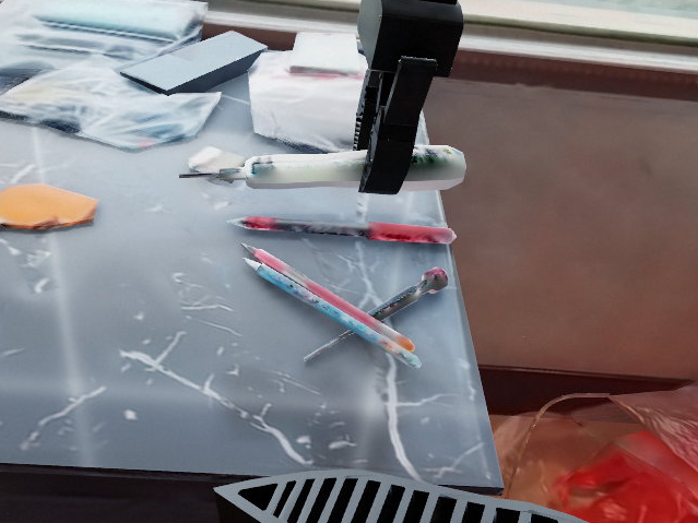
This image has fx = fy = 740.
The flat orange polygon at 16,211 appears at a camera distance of 53 cm.
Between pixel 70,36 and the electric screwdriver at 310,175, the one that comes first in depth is the electric screwdriver at 310,175.
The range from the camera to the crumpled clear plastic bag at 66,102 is 64 cm.
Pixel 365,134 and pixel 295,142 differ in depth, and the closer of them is pixel 365,134.
